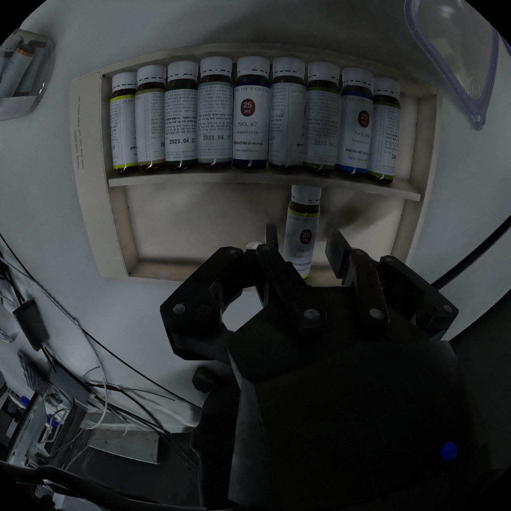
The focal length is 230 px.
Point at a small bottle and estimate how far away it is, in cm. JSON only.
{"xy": [307, 217], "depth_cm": 15.4}
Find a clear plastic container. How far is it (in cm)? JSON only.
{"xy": [465, 106], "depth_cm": 10.3}
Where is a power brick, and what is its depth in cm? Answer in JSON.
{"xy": [29, 309], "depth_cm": 24.3}
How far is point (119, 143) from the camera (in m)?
0.13
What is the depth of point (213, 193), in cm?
17.2
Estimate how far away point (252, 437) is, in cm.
4.1
